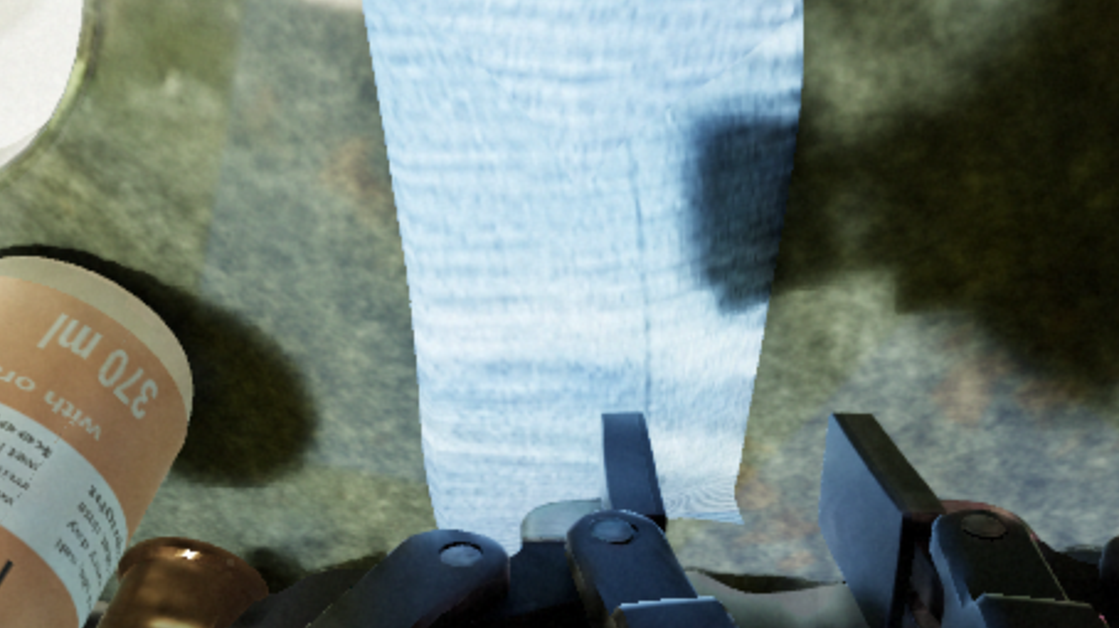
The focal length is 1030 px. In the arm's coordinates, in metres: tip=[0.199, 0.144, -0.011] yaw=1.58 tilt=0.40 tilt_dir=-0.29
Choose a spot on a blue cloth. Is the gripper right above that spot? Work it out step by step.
Blue cloth: pixel (494, 6)
Spot straight below the gripper: (725, 251)
Error right in the picture ≈ -0.049 m
Error up in the picture ≈ 0.051 m
Picture right, in the arm's axes = (cos(yaw), sin(yaw)) = (cos(1.58), sin(1.58)) = (-0.009, 1.000)
Picture up, in the arm's axes = (-sin(yaw), cos(yaw)) = (-1.000, -0.009)
Move = error right * picture right + error up * picture up = -0.049 * (-0.009, 1.000) + 0.051 * (-1.000, -0.009) = (-0.051, -0.049) m
New position = tip + move = (0.199, 0.144) + (-0.051, -0.049) = (0.148, 0.095) m
Distance to move = sqrt((-0.051)^2 + (-0.049)^2) = 0.071 m
Lined up (within 0.02 m)? 0.071 >= 0.02, so no
